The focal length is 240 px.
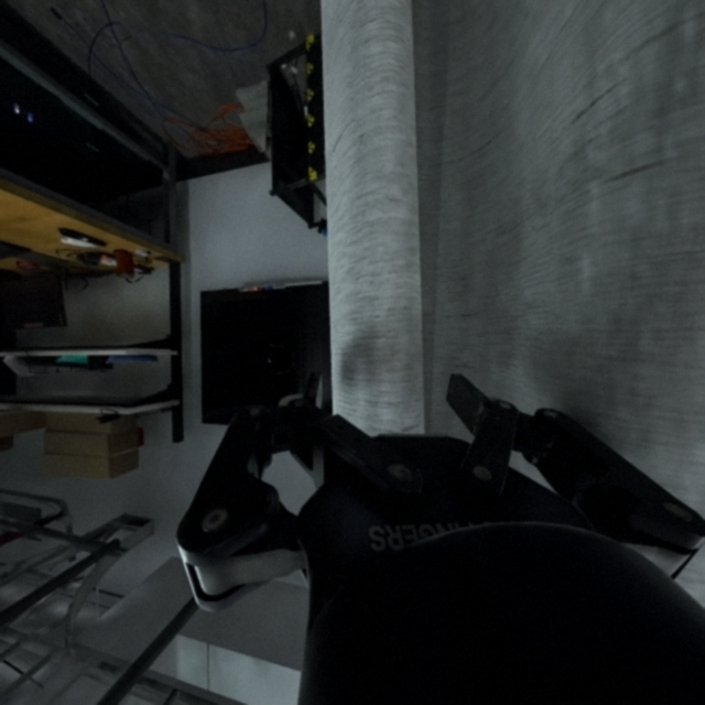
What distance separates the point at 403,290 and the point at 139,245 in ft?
6.104

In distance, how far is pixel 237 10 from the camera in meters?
0.978

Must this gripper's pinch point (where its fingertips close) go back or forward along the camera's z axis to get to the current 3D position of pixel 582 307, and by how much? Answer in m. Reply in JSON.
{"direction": "back", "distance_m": 0.057}

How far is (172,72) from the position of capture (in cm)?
118.8

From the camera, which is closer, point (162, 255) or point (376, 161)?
point (376, 161)

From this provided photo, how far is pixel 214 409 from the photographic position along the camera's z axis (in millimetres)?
1619

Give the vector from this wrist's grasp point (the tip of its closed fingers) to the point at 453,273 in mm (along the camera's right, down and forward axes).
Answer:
(71, -91, 47)

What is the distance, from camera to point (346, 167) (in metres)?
0.150

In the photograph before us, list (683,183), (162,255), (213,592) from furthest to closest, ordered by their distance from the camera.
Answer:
(162,255) > (683,183) > (213,592)

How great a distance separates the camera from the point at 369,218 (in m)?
0.139

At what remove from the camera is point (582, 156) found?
11.5 centimetres

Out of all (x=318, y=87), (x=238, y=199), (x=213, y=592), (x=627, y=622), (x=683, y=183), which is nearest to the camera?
(x=627, y=622)

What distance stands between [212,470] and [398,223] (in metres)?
0.146

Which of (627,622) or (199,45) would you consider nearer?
(627,622)

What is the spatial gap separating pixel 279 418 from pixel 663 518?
5.02 inches

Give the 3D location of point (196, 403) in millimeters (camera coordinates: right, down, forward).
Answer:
(-1101, 362, 1677)

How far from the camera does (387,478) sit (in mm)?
68

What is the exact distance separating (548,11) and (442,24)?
0.121 metres

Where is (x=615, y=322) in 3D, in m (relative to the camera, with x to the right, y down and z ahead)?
(0.116, -0.013, 0.104)

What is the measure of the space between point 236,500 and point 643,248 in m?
0.175

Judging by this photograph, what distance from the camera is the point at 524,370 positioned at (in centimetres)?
15.4

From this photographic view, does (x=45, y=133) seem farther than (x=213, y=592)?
Yes

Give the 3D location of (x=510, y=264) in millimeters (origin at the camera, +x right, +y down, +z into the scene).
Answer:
(115, -64, 173)

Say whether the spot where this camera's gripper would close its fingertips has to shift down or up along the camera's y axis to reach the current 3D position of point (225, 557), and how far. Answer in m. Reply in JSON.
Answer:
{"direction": "down", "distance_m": 0.031}

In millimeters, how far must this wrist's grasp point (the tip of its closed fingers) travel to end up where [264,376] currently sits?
1475

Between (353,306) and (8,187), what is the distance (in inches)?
65.71

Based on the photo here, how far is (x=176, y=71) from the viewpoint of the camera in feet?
3.883
